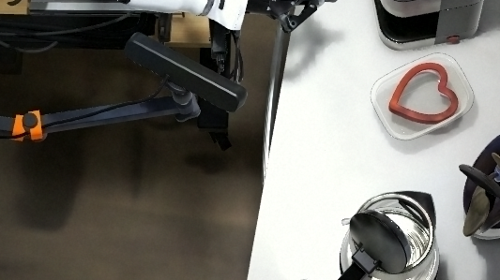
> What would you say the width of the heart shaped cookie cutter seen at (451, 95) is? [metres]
0.10 m
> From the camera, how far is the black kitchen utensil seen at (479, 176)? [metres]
2.39 m
